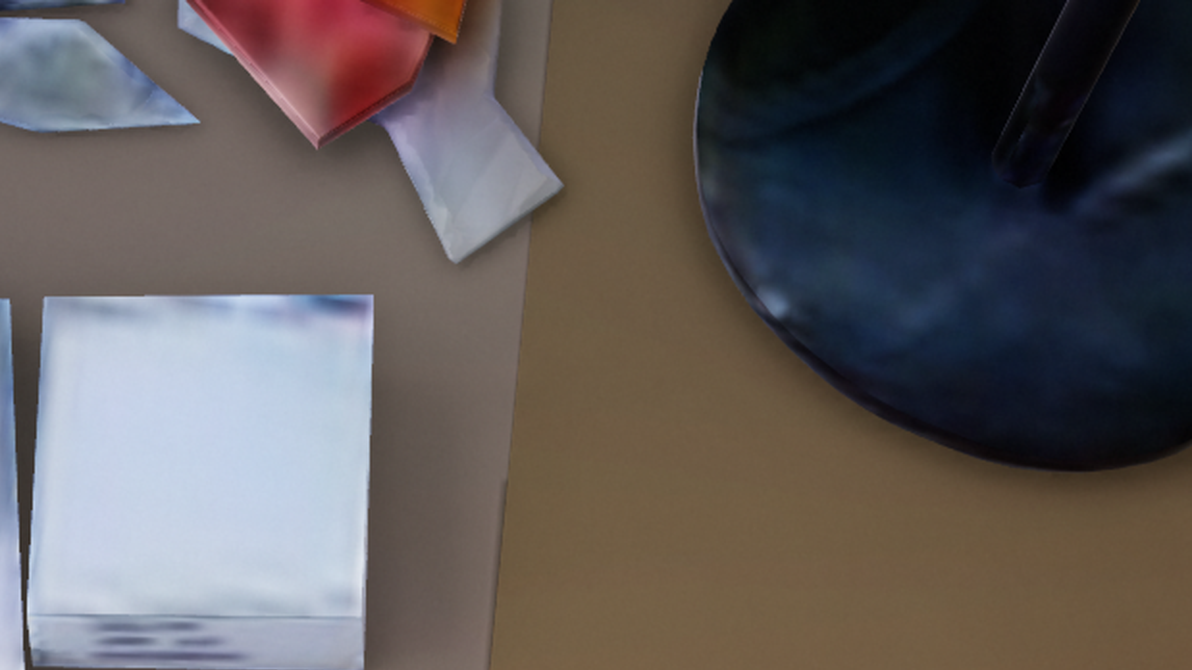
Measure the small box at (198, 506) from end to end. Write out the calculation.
Physical size ~ 10.4 cm
Edges: (194, 667), (204, 296)
Size in the image = sqrt((204 - 194)**2 + (667 - 296)**2) = 371 px
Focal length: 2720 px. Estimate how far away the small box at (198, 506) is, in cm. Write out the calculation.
Depth = focal length * physical size / size in the image = 2720 * 10.4 / 371 = 76.2 cm
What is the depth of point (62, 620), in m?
0.72
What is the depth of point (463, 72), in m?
0.84
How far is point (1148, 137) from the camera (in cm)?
83.7
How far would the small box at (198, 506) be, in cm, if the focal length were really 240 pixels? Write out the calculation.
Depth = focal length * physical size / size in the image = 240 * 10.4 / 371 = 6.7 cm
